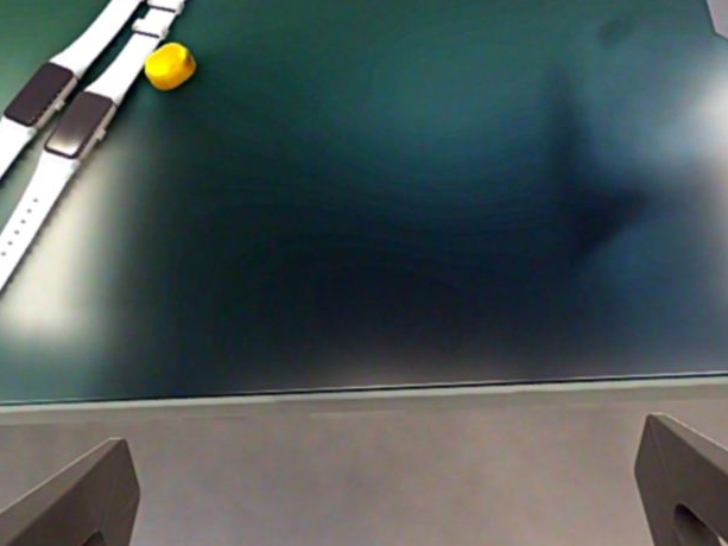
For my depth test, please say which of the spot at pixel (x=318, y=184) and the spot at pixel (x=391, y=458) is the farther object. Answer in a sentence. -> Seen from the camera, of the spot at pixel (x=318, y=184) and the spot at pixel (x=391, y=458) the further one is the spot at pixel (x=391, y=458).
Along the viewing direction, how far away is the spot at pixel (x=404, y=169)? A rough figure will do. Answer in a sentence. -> The range from the camera to the spot at pixel (x=404, y=169) is 0.31 m.
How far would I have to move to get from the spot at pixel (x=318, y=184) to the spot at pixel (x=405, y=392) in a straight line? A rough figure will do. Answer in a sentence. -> From the spot at pixel (x=318, y=184) to the spot at pixel (x=405, y=392) it is 0.11 m.
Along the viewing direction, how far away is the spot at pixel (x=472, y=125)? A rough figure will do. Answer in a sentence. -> The distance from the camera to the spot at pixel (x=472, y=125) comes out to 0.32 m.
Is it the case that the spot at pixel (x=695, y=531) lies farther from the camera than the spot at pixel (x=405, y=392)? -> no
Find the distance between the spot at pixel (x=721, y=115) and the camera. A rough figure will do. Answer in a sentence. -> The distance between the lens and the spot at pixel (x=721, y=115) is 0.29 m.
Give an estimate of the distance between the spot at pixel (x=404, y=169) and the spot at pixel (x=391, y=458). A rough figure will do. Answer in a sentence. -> The spot at pixel (x=404, y=169) and the spot at pixel (x=391, y=458) sit about 0.81 m from each other.
